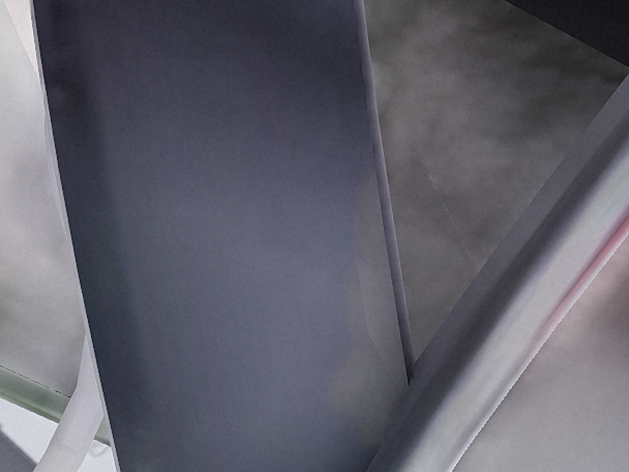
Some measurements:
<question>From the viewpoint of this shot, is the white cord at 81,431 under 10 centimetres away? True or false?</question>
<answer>false</answer>
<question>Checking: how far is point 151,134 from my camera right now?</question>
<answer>11.8 centimetres</answer>
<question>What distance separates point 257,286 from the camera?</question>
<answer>12.2 centimetres</answer>
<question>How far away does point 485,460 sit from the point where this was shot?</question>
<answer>10.5 centimetres</answer>
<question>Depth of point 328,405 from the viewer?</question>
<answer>12.4 centimetres</answer>
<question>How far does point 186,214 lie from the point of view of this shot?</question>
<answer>12.0 centimetres</answer>
